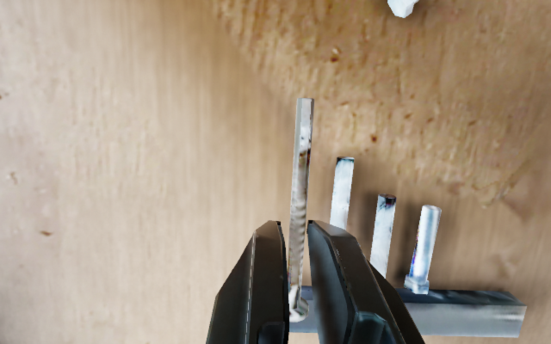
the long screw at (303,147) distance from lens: 10 cm
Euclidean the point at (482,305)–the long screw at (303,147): 12 cm
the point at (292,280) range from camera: 11 cm
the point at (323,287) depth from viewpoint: 8 cm
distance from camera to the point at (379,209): 13 cm
